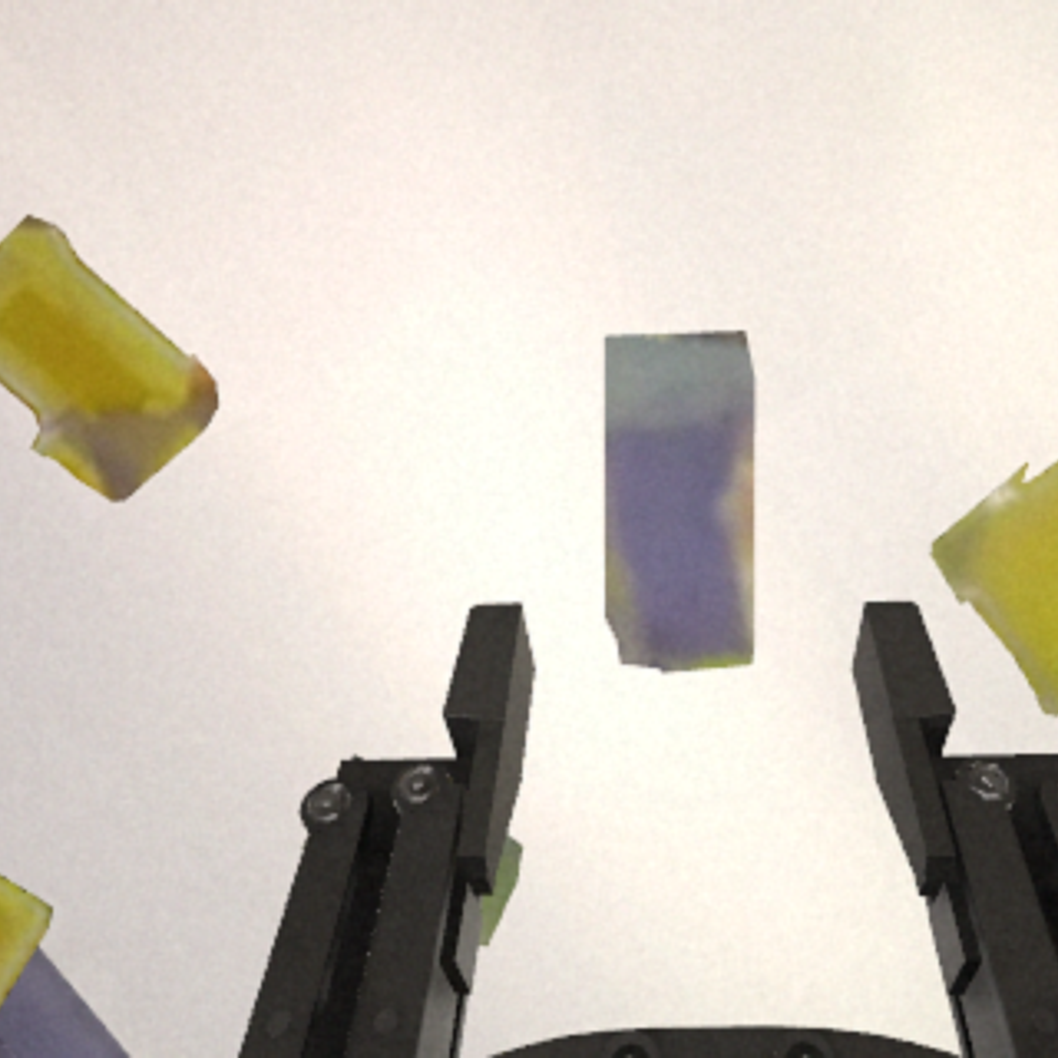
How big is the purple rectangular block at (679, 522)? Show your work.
Real size ≈ 5.6 cm
Opposite edges: (679, 334), (679, 671)
Apparent size = 671 - 334 = 337 px
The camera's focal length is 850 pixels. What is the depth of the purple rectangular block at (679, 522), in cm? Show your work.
Distance from the camera = focal length · real size / apparent size = 850 · 5.6 / 337 = 14.1 cm
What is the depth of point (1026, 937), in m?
0.085
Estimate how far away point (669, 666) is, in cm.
14.5
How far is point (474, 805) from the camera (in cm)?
9.7
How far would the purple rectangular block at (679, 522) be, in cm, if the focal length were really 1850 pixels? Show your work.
Distance from the camera = focal length · real size / apparent size = 1850 · 5.6 / 337 = 30.7 cm
